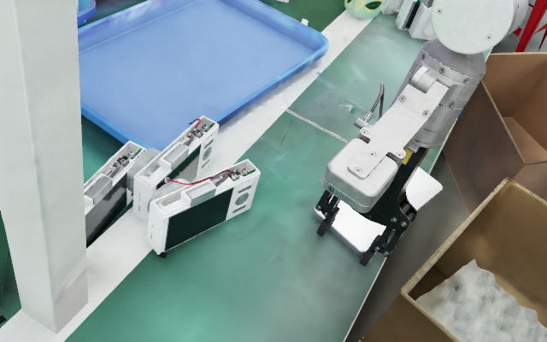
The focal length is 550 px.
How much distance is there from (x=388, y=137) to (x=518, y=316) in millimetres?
1111

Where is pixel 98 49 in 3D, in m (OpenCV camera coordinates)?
(-0.237, -0.165, 0.740)

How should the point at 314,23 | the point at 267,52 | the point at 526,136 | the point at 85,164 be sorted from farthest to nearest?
the point at 526,136 > the point at 314,23 > the point at 267,52 > the point at 85,164

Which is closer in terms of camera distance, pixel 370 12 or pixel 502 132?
pixel 370 12

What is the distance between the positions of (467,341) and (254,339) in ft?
3.000

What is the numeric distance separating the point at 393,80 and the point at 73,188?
22.83 inches

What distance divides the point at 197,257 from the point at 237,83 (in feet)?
0.950

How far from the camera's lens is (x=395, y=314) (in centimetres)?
103.0

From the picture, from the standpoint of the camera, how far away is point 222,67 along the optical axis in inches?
29.85

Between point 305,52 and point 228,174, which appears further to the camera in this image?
point 305,52

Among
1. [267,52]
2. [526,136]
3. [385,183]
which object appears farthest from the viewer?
[526,136]

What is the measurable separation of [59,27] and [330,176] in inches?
7.94

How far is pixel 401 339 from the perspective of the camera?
105.0cm

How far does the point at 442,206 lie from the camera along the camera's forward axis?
1738mm

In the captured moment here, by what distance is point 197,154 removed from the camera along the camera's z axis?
0.569m

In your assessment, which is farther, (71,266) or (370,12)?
(370,12)

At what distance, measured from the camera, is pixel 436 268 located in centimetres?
155.0

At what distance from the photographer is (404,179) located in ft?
1.658

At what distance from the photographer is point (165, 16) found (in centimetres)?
82.8

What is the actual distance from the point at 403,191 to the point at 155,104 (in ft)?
1.072

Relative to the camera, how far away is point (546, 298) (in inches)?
52.25

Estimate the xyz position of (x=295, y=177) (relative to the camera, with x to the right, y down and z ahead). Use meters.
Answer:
(0.026, 0.008, 0.639)

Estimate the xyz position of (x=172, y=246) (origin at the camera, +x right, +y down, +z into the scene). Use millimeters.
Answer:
(-98, 73, 528)
